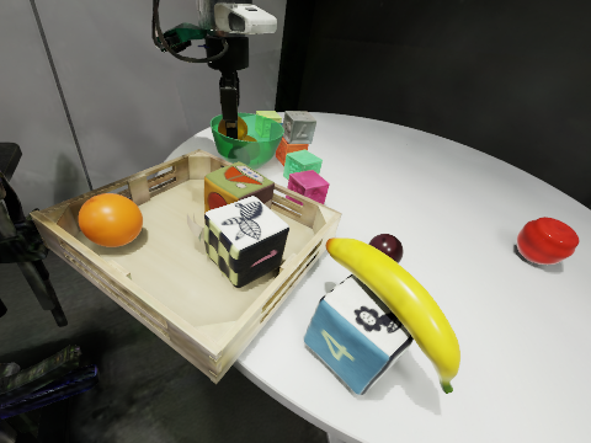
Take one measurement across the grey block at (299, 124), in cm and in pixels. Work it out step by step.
True size ≈ 7.3 cm
Opposite edges: (299, 110), (299, 143)
Apparent size = 143 - 110 = 33 px
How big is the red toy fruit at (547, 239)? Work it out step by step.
True size ≈ 7.8 cm
Opposite edges: (536, 263), (557, 220)
Apparent size = √((557 - 536)² + (263 - 220)²) = 48 px
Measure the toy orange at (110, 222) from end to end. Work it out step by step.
True size ≈ 6.9 cm
Opposite edges: (110, 193), (110, 247)
Apparent size = 247 - 193 = 54 px
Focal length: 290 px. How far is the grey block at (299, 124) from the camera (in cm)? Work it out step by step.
Depth = focal length · true size / apparent size = 290 · 7.3 / 33 = 64.2 cm
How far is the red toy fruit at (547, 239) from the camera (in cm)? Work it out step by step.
Depth = focal length · true size / apparent size = 290 · 7.8 / 48 = 47.1 cm
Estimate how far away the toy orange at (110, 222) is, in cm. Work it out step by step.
Depth = focal length · true size / apparent size = 290 · 6.9 / 54 = 37.1 cm
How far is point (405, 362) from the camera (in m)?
0.33
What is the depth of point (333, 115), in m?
1.02
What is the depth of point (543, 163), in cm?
85.7
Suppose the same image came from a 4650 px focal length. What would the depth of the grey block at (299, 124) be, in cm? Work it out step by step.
Depth = focal length · true size / apparent size = 4650 · 7.3 / 33 = 1028.6 cm
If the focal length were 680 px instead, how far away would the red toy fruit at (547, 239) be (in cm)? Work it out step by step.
Depth = focal length · true size / apparent size = 680 · 7.8 / 48 = 110.5 cm
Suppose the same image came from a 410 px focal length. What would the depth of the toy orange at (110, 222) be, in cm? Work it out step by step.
Depth = focal length · true size / apparent size = 410 · 6.9 / 54 = 52.4 cm
